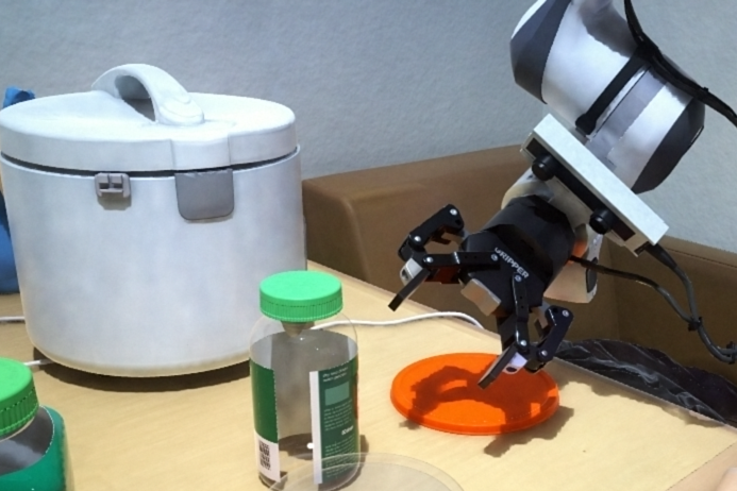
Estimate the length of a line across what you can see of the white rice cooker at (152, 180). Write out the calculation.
True span ≈ 28.5 cm
Opposite edges: (135, 64), (181, 373)
Apparent span = √((181 − 135)² + (373 − 64)²) = 312 px
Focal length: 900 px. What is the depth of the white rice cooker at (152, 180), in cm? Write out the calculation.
Distance from the camera = focal length × true span ÷ apparent span = 900 × 28.5 ÷ 312 = 82.2 cm
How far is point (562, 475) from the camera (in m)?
0.73
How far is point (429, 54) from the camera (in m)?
1.58
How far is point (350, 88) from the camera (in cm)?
147.0
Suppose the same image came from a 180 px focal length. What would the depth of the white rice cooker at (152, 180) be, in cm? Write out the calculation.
Distance from the camera = focal length × true span ÷ apparent span = 180 × 28.5 ÷ 312 = 16.4 cm
